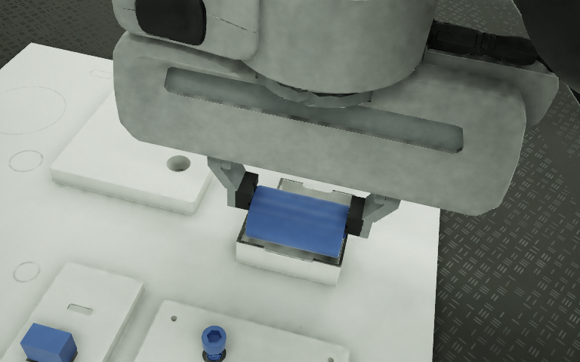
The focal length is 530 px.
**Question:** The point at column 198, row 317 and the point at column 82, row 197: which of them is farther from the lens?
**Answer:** point at column 82, row 197

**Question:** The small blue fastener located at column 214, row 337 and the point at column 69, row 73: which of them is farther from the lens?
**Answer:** point at column 69, row 73

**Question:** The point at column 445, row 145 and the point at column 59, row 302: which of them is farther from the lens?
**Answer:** point at column 59, row 302

